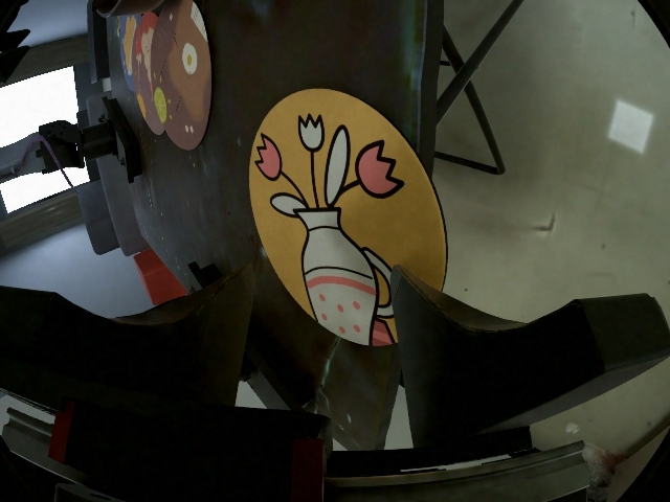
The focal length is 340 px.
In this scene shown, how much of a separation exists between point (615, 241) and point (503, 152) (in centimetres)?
35.4

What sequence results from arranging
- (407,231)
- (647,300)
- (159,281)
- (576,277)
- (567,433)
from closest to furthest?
(647,300)
(407,231)
(576,277)
(567,433)
(159,281)

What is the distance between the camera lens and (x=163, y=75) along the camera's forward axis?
28.9 cm

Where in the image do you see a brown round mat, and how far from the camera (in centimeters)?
(194,61), 23.7 centimeters

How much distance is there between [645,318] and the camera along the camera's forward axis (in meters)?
0.032

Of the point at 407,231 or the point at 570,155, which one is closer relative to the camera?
the point at 407,231

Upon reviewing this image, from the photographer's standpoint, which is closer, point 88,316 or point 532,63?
point 88,316

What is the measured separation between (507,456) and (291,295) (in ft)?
3.819

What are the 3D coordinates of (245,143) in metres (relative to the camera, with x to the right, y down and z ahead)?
(-0.065, -0.078, 0.231)

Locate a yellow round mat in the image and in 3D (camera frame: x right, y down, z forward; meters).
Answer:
[293,137], at (-0.024, -0.065, 0.186)

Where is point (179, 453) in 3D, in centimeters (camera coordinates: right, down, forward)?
(-1.5, 2.0, 2.6)

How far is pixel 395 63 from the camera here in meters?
0.126

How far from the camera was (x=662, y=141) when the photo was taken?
0.440 m

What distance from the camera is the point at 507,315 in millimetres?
892

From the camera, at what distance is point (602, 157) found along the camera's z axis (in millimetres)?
561

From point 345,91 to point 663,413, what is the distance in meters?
1.146

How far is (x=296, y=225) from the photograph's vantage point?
21.5 cm

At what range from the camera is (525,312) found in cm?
84.4

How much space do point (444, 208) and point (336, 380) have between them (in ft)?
2.538
